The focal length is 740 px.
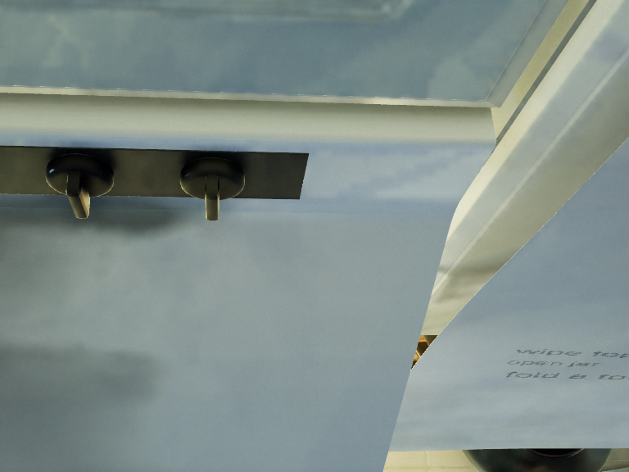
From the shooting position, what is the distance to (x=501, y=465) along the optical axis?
95.0cm

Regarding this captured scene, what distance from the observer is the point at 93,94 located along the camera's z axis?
11.99 inches

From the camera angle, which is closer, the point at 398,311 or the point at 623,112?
the point at 623,112

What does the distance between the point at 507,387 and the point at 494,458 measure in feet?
1.301

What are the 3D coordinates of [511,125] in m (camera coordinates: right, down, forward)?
(0.090, -0.050, 0.343)

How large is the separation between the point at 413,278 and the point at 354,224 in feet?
0.132

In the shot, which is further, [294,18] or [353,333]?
[353,333]

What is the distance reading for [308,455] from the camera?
36.4 cm

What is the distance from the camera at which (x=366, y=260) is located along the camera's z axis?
1.232 feet

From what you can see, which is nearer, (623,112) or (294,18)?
(294,18)

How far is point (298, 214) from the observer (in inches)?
14.61

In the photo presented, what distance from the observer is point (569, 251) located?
1.233 feet

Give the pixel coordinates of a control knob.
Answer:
[83,170]

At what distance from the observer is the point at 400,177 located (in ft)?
1.144

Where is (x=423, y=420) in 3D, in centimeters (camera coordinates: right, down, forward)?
(10.0, 17.0, 68.8)

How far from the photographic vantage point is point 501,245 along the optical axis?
431mm

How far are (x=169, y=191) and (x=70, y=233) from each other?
5.4 cm

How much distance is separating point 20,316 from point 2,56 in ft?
0.436
